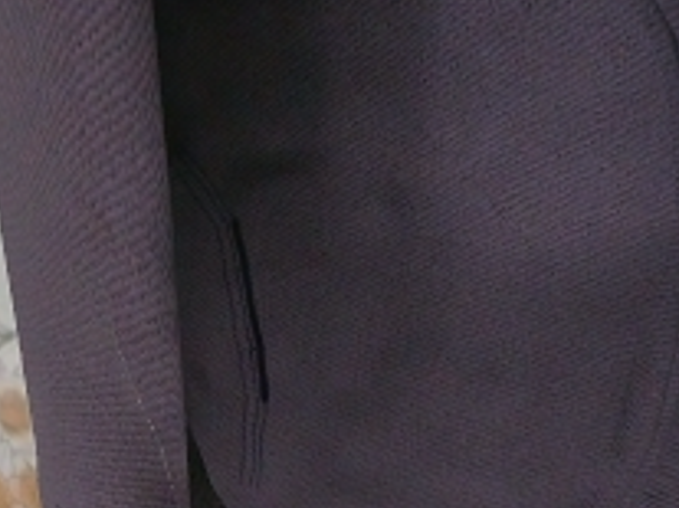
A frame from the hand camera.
Find the distance between the spot at (309,139) and the camera. Give it in millimeters.
152 millimeters
From this vantage point, how far off is the spot at (73,339)? Give it in millimeters.
88 millimeters
Where along the depth axis is the spot at (162,195), counting from the camera? Give it in millimeters.
65 millimeters
Camera-to-spot at (309,122) range? Give it in millimeters.
151 millimeters
How distant is the spot at (309,139) from the spot at (309,122)? Give it in millimeters.
4 millimeters
What's the z-distance of the spot at (385,155) from the camera? Give it in millimeters.
149 millimeters
What's the depth of the spot at (237,463) in this frame? Give it in millimeters.
181 millimeters
